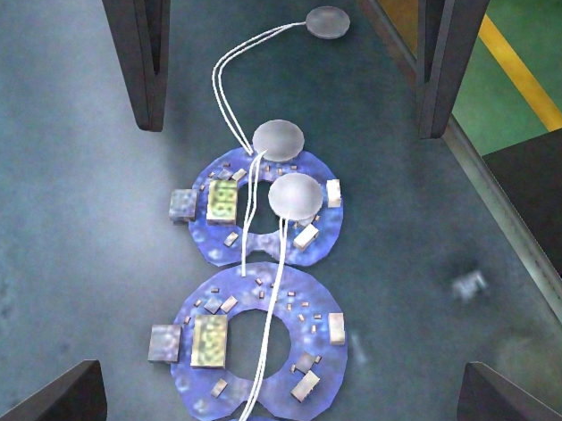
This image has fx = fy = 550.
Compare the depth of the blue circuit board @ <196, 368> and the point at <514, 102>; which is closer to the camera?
blue circuit board @ <196, 368>

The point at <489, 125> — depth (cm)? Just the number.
113.6

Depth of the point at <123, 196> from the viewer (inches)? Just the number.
6.9

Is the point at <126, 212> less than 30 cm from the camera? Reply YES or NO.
YES

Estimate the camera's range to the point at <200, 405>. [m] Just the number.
0.142

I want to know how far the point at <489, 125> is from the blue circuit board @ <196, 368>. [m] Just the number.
1.113

